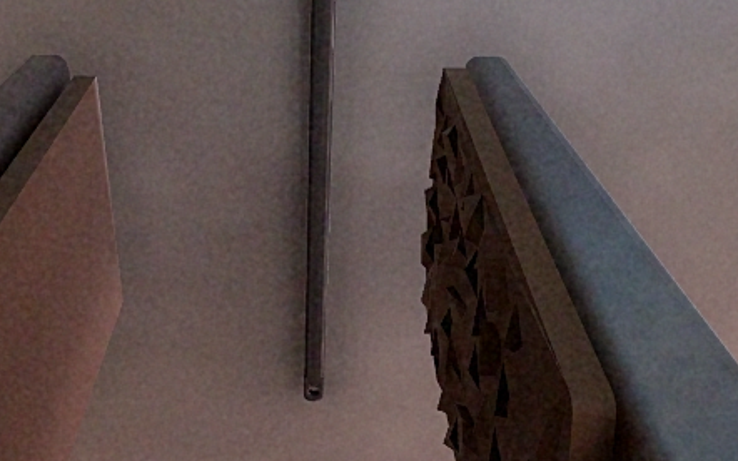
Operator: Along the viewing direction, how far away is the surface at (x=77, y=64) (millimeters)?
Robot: About 108 mm.
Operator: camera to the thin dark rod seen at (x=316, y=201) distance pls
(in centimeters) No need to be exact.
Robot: Around 11 cm.
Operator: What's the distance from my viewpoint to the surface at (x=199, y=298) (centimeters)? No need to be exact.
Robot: Estimated at 12 cm.
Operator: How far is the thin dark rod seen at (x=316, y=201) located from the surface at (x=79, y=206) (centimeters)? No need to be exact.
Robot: Approximately 4 cm.
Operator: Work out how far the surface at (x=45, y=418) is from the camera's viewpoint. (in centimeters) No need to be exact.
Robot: Looks like 6 cm.
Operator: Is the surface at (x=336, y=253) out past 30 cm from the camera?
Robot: No.
